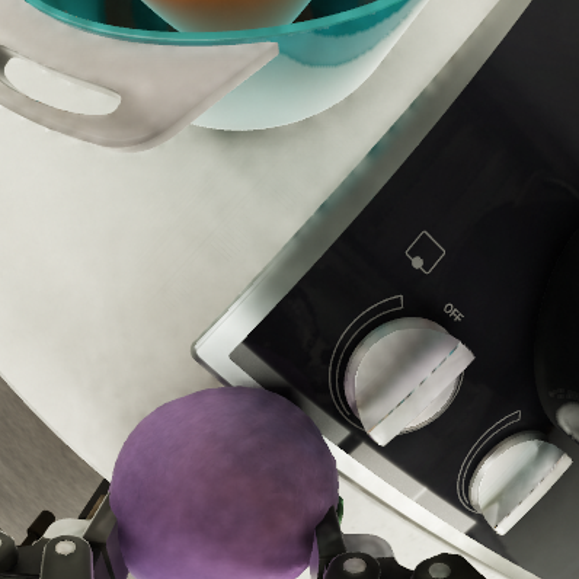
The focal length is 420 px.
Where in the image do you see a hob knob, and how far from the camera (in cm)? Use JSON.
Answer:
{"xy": [422, 355], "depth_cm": 13.0}

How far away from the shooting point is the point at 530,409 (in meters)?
0.15

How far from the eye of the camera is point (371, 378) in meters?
0.14

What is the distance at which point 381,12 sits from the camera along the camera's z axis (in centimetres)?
5.4

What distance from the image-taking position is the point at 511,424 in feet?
0.49

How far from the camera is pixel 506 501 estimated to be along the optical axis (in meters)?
0.14

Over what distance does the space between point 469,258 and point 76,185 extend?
5.57 inches

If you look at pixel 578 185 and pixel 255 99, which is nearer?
pixel 255 99

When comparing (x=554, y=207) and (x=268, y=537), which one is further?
(x=554, y=207)

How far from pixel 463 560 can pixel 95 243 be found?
0.14 meters

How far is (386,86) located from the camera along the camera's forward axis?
13.2 cm

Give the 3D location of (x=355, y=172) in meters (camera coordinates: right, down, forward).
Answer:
(0.022, -0.038, 0.131)

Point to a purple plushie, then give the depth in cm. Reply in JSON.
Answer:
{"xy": [189, 498], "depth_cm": 8.9}

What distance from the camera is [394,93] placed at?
0.13 meters

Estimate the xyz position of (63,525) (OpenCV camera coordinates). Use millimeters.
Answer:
(-59, 68, 91)

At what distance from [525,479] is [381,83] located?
0.532 feet

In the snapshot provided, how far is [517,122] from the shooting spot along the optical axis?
0.13 meters

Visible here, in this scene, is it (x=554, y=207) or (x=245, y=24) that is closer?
(x=245, y=24)

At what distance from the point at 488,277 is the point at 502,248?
12 mm
